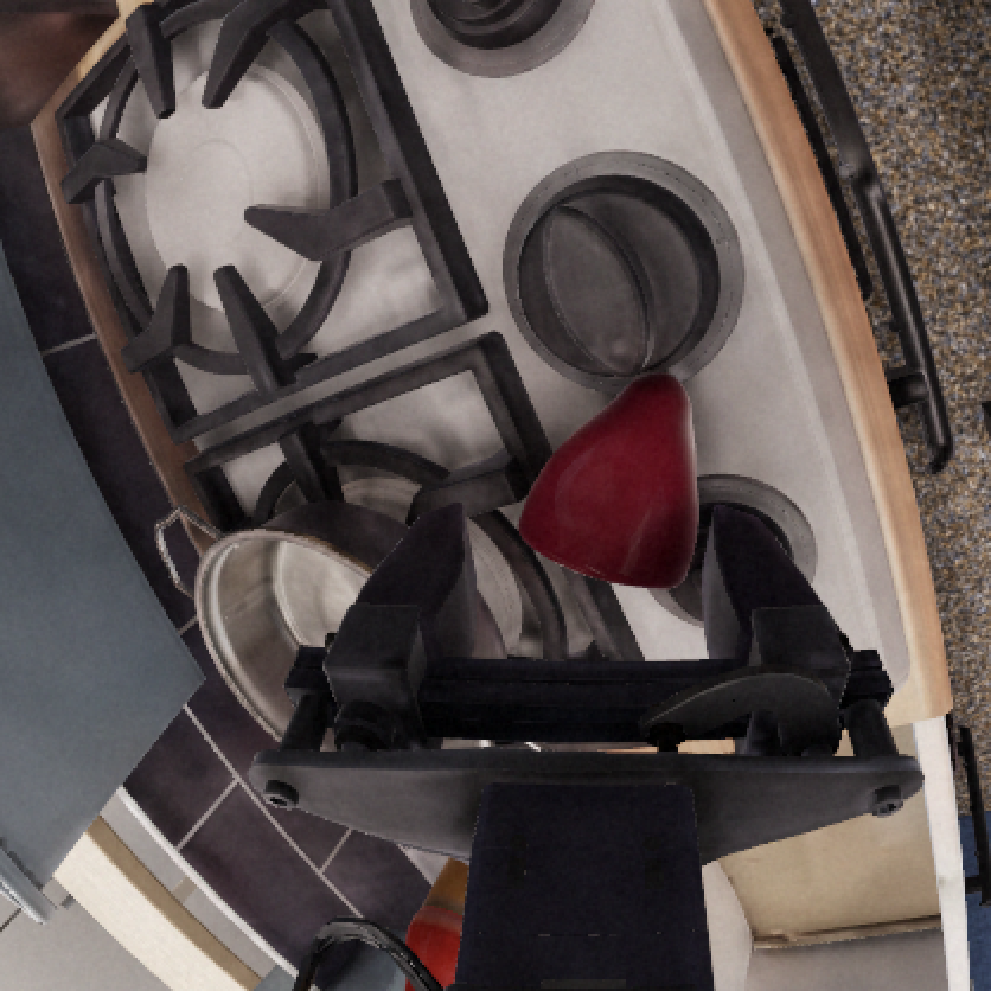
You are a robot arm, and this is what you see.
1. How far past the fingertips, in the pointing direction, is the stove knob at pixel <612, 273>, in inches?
0.8 in
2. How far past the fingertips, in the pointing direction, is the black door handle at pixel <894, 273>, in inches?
3.3 in
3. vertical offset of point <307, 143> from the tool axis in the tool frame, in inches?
3.2 in up
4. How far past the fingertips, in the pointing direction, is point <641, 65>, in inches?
1.7 in
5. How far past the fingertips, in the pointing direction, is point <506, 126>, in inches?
2.0 in
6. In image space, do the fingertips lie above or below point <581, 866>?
above
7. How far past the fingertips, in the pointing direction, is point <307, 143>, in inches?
2.5 in
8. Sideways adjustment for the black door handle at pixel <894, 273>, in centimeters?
9.5 cm right
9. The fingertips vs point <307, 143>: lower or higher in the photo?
lower
